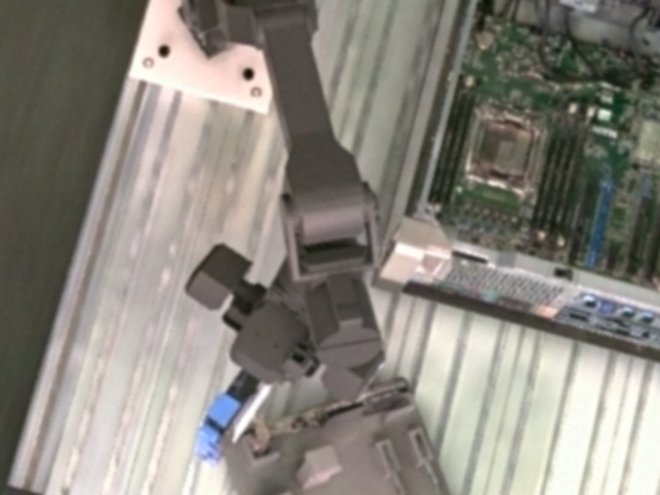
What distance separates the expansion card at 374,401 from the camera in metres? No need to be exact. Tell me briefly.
Its depth is about 2.4 metres.
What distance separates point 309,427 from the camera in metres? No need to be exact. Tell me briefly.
Its depth is about 2.5 metres.
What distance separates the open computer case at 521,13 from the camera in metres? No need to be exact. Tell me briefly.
Its depth is about 2.6 metres.
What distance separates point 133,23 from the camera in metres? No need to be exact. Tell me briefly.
Its depth is about 3.4 metres.
